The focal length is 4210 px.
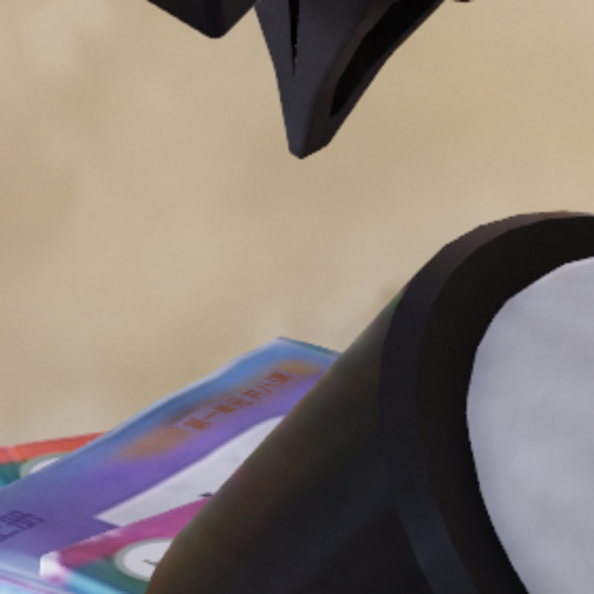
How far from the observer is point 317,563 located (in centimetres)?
47.3

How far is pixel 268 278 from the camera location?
5.852ft

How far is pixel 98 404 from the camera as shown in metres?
1.765

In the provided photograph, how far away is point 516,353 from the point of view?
1.557 ft

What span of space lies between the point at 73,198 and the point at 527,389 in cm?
126.1

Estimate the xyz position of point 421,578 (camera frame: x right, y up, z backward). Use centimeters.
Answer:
(1.3, -3.0, -45.8)

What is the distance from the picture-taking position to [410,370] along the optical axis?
0.473 m

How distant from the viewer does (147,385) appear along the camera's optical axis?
1.774 m

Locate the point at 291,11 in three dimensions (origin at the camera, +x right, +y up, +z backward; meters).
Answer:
(-0.001, 0.080, -1.177)

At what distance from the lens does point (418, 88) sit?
1786 mm

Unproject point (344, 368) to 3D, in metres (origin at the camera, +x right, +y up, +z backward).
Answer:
(0.006, -0.008, -0.488)

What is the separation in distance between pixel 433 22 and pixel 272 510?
130.1 cm

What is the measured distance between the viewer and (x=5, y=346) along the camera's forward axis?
173.3 cm

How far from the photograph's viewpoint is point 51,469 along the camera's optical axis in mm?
1172

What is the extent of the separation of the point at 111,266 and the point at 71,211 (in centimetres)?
3.3
